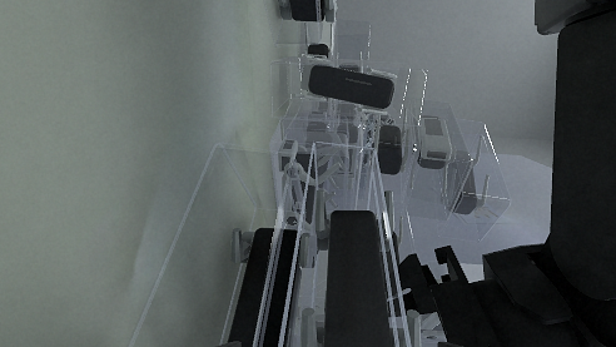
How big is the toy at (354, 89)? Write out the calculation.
Real span ≈ 15.7 cm
Opposite edges: (270, 85), (424, 94)
Apparent span = sqrt((424 - 270)^2 + (94 - 85)^2) = 154 px
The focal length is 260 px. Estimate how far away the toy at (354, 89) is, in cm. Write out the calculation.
Depth = focal length * real span / apparent span = 260 * 15.7 / 154 = 26.5 cm
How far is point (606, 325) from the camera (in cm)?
14.6
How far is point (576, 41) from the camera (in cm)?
13.4
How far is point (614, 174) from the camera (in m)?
0.123
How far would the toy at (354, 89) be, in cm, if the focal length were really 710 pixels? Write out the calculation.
Depth = focal length * real span / apparent span = 710 * 15.7 / 154 = 72.4 cm
